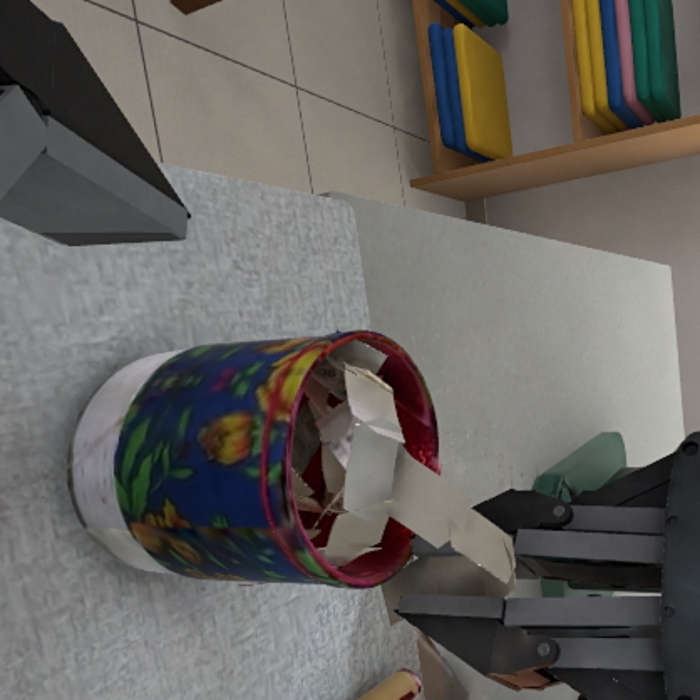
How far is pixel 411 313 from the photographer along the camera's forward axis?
0.432m

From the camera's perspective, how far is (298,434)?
255 millimetres

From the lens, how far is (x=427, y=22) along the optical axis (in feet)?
6.149

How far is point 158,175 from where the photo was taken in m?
0.146

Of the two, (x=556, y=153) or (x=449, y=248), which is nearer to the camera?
(x=449, y=248)

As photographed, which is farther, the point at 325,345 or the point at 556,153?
the point at 556,153

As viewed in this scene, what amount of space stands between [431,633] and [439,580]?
21 mm

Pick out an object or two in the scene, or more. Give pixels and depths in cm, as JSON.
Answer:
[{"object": "small beige thread spool", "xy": [379, 699], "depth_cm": 31.2}]

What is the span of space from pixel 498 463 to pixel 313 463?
0.282 meters

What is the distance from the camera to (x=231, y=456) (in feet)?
0.624

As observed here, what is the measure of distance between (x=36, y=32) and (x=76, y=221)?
3.5 cm

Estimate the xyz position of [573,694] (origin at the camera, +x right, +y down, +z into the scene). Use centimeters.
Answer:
(22.3, 34.4, 59.5)

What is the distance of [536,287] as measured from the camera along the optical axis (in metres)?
0.613

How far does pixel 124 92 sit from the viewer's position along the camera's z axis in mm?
1238

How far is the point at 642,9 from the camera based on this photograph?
152.0cm

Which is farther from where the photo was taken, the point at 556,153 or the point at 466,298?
the point at 556,153

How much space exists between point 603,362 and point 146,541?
2.213ft

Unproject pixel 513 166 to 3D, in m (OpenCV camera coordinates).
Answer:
(0.449, -0.475, 1.735)
